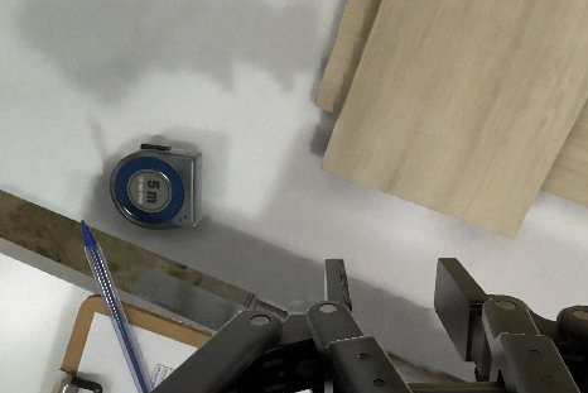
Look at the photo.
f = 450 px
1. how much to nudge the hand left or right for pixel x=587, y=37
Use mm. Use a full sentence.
Lining my fingers up with pixel x=587, y=37 takes a sideways move of 168 mm right.
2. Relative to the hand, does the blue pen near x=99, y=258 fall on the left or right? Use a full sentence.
From the hand's current position, the blue pen near x=99, y=258 is to the left.
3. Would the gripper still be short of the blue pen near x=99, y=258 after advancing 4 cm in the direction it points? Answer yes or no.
yes
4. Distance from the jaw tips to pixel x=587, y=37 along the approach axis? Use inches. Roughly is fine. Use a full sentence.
Moving straight along its axis, the tool tip reaches the level of pixel x=587, y=37 after 8 in.
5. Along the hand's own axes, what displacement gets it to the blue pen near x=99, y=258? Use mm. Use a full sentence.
The hand-frame displacement from the fingertips to the blue pen near x=99, y=258 is 144 mm left, 19 mm down and 73 mm forward.
